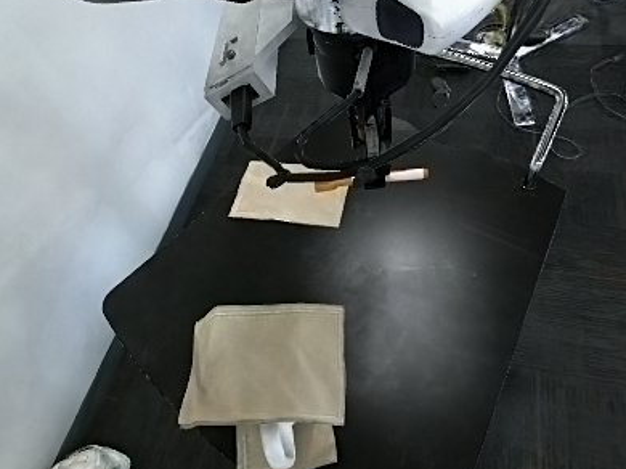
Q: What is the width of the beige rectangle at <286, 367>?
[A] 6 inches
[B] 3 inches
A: A
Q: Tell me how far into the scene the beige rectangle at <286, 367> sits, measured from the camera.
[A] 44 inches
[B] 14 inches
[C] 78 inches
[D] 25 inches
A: B
